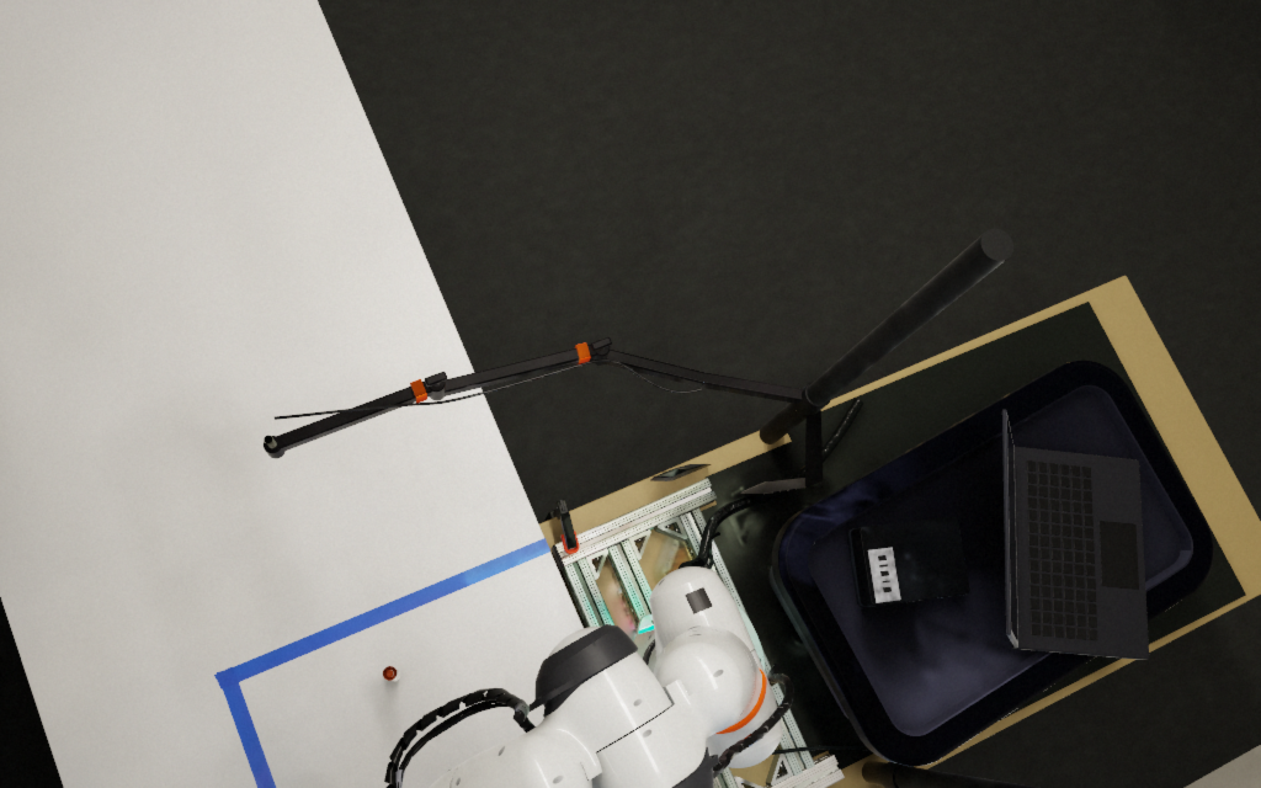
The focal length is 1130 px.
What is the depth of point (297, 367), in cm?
179.2
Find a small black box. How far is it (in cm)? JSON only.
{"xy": [918, 549], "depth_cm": 163.0}
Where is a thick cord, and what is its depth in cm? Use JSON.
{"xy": [716, 521], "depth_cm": 181.3}
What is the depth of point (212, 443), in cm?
173.9
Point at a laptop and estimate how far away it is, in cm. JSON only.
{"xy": [1085, 557], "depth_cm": 170.3}
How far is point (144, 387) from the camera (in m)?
1.75
